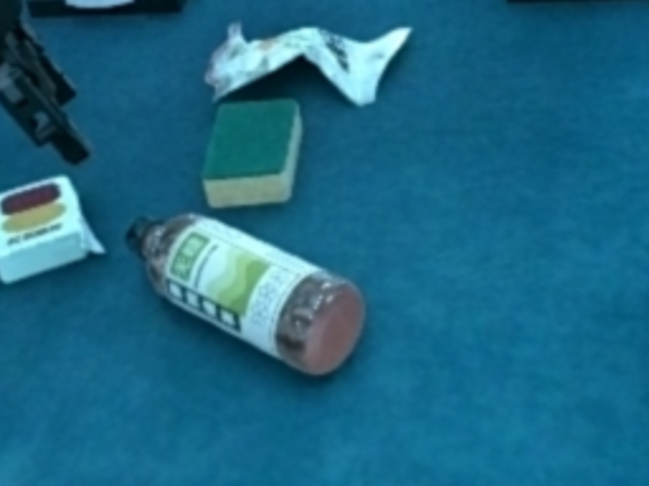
[request] Please work out how wide the drink bottle at (196, 259) is. Report lengths in cm.
[reply] Around 6.3 cm.
[request] How far is the white snack packet at (16, 236) away from the drink bottle at (196, 259)? Report lengths in cm.
[reply] Around 17.8 cm.
